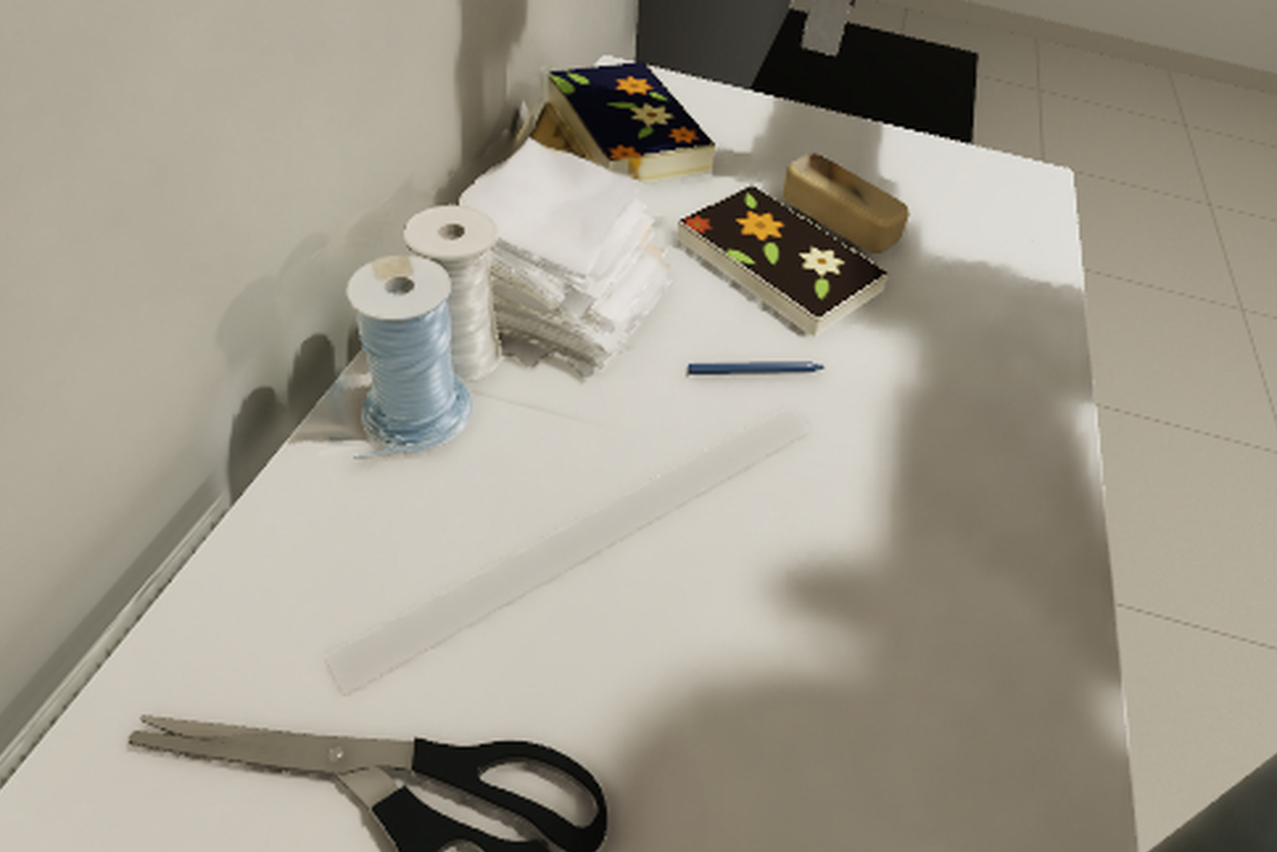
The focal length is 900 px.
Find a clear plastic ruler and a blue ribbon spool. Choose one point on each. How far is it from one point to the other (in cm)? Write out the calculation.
Clear plastic ruler: at (470, 597), depth ~ 47.6 cm
Blue ribbon spool: at (407, 378), depth ~ 51.1 cm
Difference in the image plane ~ 12.3 cm
Depth difference = 51.1 - 47.6 = 3.5 cm
Distance = sqrt(difference in the image plane**2 + depth difference**2) = sqrt(12.3**2 + 3.5**2) = 12.8 cm
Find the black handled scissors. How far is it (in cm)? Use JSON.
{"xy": [465, 768], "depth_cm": 40.6}
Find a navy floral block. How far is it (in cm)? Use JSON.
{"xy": [645, 122], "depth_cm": 80.1}
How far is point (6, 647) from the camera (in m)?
0.419
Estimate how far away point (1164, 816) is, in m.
1.186
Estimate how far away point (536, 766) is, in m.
0.421
